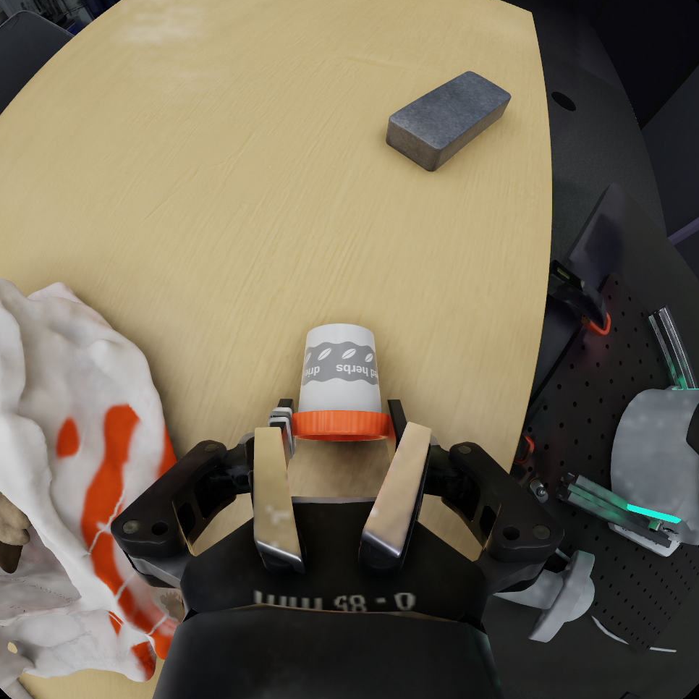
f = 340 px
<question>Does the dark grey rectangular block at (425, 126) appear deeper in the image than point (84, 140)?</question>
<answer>No</answer>
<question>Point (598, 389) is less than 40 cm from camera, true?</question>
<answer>Yes</answer>
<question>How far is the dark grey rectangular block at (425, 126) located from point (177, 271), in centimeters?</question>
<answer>21.0 cm</answer>
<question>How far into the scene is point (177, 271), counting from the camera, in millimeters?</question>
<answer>213 mm</answer>
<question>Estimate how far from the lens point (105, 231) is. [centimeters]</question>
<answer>21.9 cm</answer>
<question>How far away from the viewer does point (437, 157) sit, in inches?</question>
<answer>8.4 in</answer>
